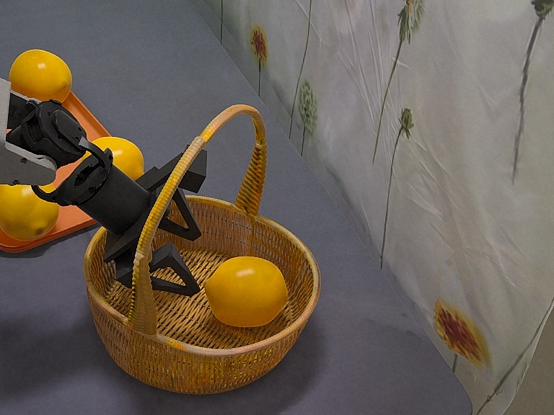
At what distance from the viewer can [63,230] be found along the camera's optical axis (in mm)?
1358

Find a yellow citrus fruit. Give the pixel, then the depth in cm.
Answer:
[259,284], 122.5 cm

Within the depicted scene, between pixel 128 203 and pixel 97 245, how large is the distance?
12.6 centimetres

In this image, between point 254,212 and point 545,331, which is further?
point 545,331

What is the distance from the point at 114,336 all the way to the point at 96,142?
0.298 metres

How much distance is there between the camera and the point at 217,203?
1312 mm

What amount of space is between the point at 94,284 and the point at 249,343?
0.608ft

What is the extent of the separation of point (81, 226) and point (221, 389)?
30.0 centimetres

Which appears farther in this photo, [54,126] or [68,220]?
[68,220]

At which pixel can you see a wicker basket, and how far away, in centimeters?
[145,326], 114.5 centimeters

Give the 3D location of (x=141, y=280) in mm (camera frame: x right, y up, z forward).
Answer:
(-131, -71, 1096)

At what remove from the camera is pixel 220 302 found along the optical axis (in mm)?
1230

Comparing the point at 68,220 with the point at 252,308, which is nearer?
the point at 252,308

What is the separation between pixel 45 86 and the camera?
1491 mm

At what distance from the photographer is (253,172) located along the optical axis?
4.162 feet

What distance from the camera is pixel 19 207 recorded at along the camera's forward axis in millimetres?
1311

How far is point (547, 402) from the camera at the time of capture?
85.84 inches

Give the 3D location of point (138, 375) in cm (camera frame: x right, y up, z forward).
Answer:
(-14.7, -18.0, 121.1)

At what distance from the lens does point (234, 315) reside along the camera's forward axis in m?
1.232
